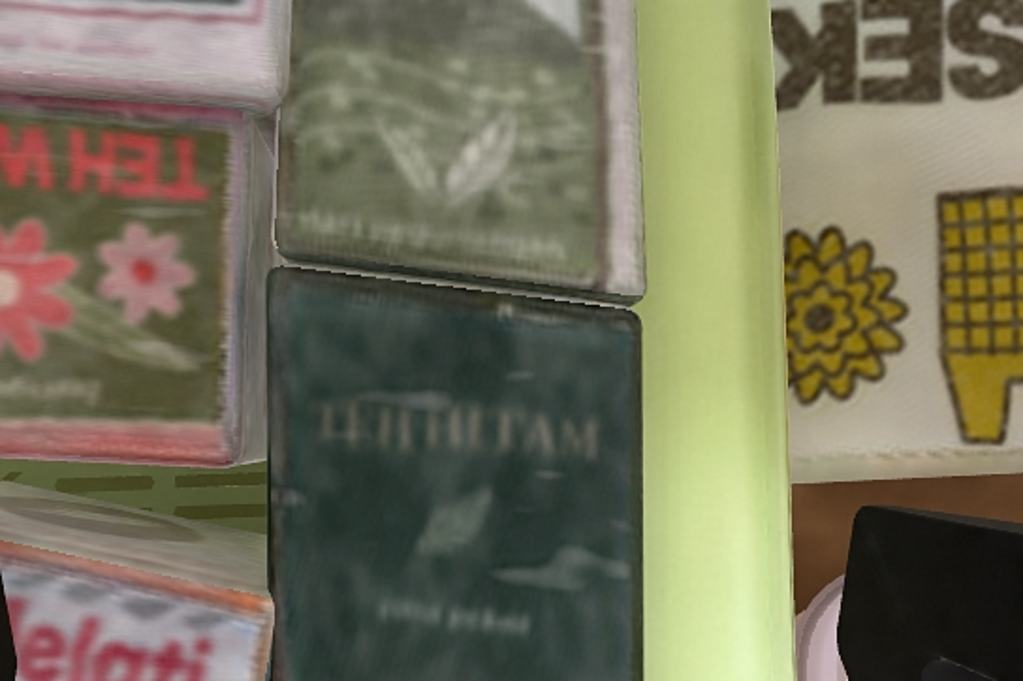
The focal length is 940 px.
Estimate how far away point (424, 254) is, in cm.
12.9
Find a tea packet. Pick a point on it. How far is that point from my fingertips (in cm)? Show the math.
Where the fingertips would meet: pixel (424, 590), depth ≈ 8.4 cm
Tea packet: pixel (448, 633), depth ≈ 12.4 cm
Forward = object depth - fingertip depth = 12.4 - 8.4 = 4.0 cm
Right of the fingertips ≈ 0.2 cm
Down from the fingertips ≈ 1.4 cm
Distance = sqrt(forward^2 + right^2 + down^2) = sqrt(4.0^2 + 0.2^2 + 1.4^2) = 4.2 cm
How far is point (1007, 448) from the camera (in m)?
0.187
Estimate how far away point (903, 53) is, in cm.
18.7
